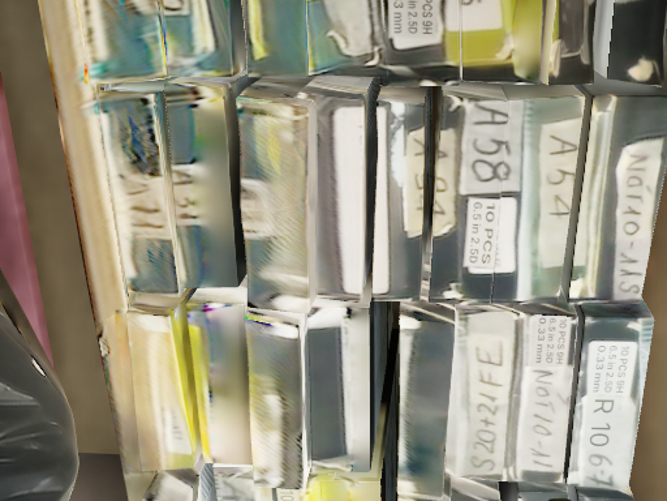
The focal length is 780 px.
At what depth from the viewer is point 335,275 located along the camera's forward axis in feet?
1.21

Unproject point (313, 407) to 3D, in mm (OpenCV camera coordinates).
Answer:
(-10, 80, 398)

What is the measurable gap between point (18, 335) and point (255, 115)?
0.689ft

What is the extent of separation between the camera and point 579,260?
347 millimetres

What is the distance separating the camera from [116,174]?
372mm

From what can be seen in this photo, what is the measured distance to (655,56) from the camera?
316mm

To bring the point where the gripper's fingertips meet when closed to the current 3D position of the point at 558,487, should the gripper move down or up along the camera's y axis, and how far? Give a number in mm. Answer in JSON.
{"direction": "down", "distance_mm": 77}

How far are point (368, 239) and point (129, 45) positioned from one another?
144 mm

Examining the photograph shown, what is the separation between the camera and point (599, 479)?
1.260ft

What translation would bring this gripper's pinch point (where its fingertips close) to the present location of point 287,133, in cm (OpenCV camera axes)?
(-2.1, -9.1, 21.7)

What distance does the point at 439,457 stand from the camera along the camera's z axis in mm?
375

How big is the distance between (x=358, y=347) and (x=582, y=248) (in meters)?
0.12

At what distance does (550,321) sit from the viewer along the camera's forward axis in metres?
0.36

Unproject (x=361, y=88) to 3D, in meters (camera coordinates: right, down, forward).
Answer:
(0.013, -0.075, 0.360)

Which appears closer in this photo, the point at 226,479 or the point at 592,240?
the point at 592,240

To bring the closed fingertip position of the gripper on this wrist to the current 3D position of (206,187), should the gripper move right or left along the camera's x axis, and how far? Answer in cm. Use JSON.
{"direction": "left", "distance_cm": 6.1}

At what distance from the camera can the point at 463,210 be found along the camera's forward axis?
1.134 feet

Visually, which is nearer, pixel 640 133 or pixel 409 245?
pixel 640 133

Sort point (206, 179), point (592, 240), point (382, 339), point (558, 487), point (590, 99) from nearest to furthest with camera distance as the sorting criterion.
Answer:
point (590, 99) < point (592, 240) < point (206, 179) < point (558, 487) < point (382, 339)

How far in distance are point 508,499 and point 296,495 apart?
12.0 centimetres

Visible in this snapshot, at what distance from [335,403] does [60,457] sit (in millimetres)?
142

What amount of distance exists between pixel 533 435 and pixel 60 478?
23.5 cm

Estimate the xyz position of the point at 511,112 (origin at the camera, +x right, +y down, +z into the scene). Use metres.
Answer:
(0.075, -0.058, 0.329)

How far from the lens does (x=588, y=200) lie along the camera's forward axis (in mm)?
337

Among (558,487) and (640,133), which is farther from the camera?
(558,487)

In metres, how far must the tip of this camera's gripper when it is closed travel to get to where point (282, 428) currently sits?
0.28

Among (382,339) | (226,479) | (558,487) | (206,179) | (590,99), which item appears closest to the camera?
(590,99)
